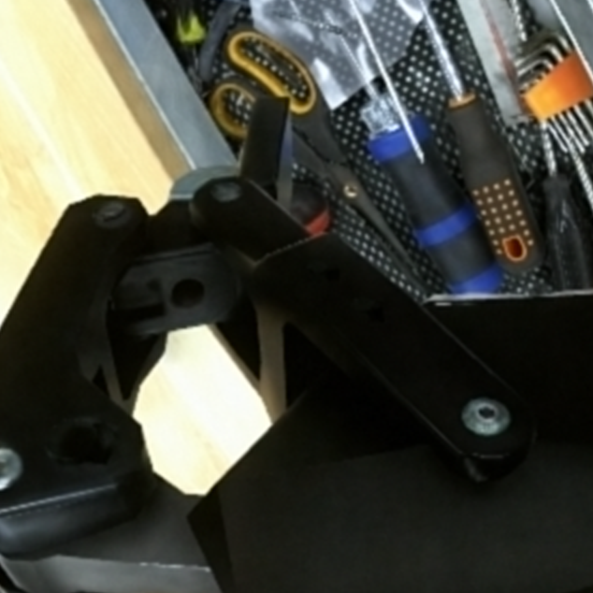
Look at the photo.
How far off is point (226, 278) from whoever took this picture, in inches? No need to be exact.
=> 4 inches
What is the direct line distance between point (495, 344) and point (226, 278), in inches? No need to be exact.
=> 2 inches
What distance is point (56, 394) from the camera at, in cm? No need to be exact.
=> 8 centimetres
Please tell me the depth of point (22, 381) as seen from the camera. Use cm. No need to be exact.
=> 8 centimetres
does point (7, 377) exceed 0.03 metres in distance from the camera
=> Yes
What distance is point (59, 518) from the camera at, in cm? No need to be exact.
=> 7 centimetres
